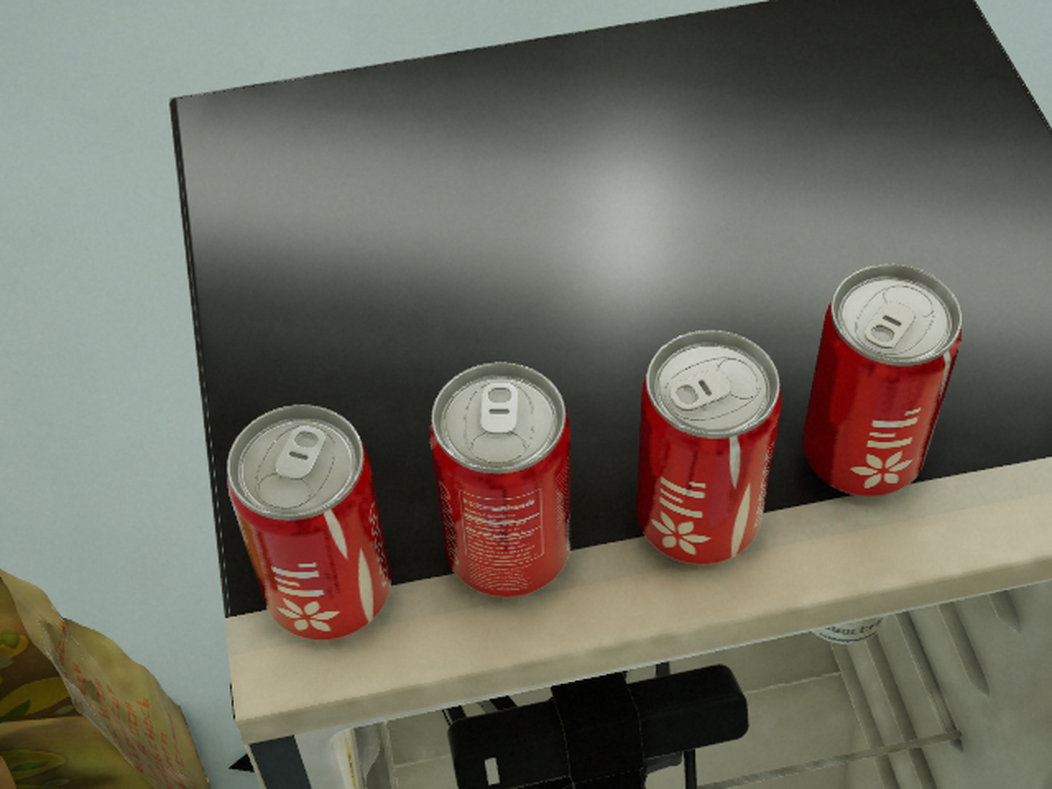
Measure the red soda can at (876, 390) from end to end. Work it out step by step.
Actual size ≈ 10.7 cm
Opposite edges: (851, 494), (908, 266)
Size in the image = sqrt((908 - 851)^2 + (494 - 266)^2) = 235 px
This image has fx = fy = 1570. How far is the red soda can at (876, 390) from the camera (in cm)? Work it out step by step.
Distance = focal length * actual size / size in the image = 1570 * 10.7 / 235 = 71.5 cm
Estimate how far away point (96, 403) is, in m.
1.782
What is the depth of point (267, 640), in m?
0.676
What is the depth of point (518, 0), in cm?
218.5
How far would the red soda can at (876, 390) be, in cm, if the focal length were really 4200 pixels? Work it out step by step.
Distance = focal length * actual size / size in the image = 4200 * 10.7 / 235 = 191.2 cm
